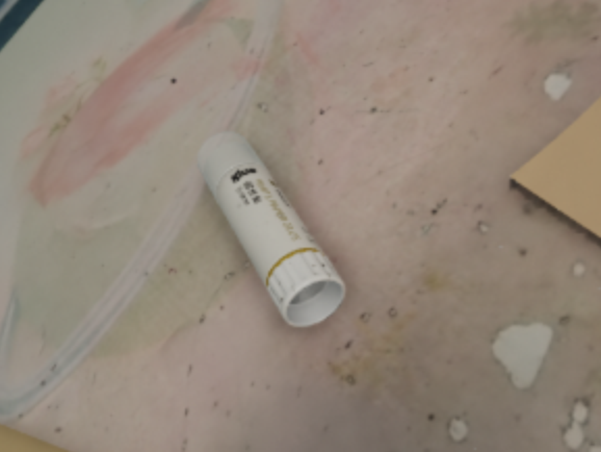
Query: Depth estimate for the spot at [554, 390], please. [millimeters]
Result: About 211 mm.
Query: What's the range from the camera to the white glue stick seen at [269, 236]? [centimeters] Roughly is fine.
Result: About 26 cm.
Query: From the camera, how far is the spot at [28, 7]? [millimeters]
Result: About 551 mm.
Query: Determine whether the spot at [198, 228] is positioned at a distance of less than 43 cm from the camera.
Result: Yes.
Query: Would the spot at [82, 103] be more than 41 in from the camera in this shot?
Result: No.
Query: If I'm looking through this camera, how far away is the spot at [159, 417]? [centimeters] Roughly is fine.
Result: About 28 cm.
